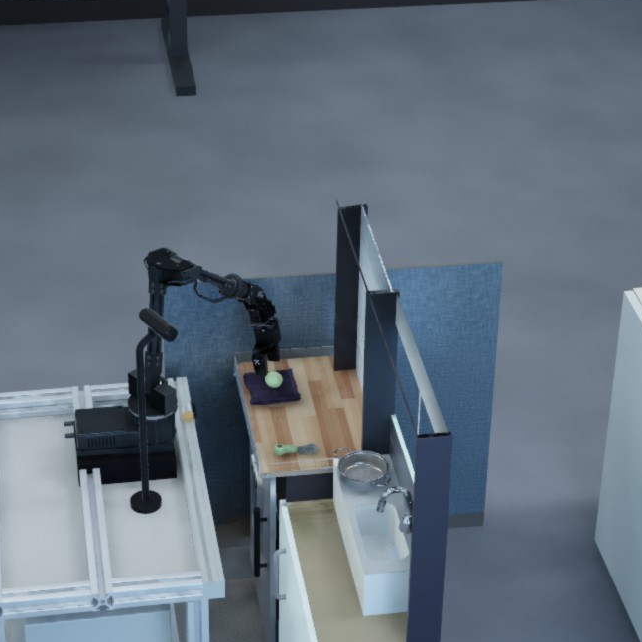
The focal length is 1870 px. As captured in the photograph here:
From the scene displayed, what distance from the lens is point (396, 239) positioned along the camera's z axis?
542.7 cm

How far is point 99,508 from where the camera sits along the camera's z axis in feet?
11.563

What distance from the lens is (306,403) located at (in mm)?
3810

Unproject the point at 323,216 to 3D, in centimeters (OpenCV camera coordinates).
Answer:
(0.9, -30.8, 553.6)

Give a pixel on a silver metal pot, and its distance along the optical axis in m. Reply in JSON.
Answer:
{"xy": [355, 472], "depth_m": 3.577}

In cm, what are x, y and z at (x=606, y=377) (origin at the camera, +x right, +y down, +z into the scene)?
(73.8, 14.6, 483.4)

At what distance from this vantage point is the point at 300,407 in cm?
379.8

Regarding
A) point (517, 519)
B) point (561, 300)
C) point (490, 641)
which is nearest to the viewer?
point (490, 641)

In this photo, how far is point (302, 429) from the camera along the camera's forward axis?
12.249 ft

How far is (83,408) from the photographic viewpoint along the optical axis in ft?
12.540

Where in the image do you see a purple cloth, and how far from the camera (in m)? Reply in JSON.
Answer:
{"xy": [288, 395], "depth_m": 3.811}

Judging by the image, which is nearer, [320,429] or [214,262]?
[320,429]

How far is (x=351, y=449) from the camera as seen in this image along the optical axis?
3.676 metres

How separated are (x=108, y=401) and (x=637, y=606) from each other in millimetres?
1183

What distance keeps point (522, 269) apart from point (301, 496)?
181.5 centimetres

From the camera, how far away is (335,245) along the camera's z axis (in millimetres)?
5392

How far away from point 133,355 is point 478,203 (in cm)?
128.8

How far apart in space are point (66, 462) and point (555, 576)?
1.153m

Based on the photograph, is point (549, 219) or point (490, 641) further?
point (549, 219)
